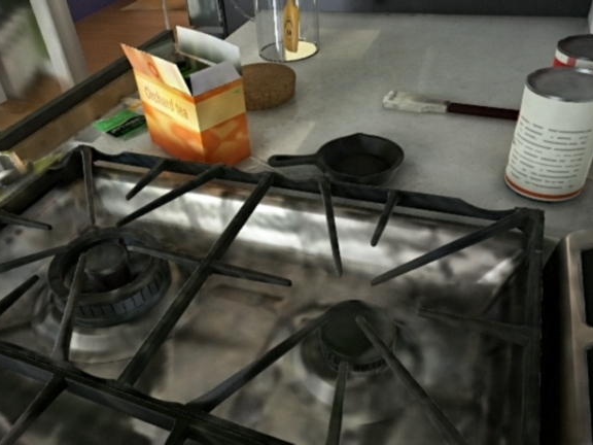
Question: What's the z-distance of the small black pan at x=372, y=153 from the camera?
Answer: 61.8 cm.

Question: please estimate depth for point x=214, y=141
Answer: 58.8 cm.

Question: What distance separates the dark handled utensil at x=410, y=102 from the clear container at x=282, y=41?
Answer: 26.9 cm.

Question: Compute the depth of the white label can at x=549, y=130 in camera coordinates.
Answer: 48.9 cm.

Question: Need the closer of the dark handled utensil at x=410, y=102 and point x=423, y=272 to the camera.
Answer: Point x=423, y=272.

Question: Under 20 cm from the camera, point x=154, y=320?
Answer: No.

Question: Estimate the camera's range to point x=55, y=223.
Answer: 56.6 cm.

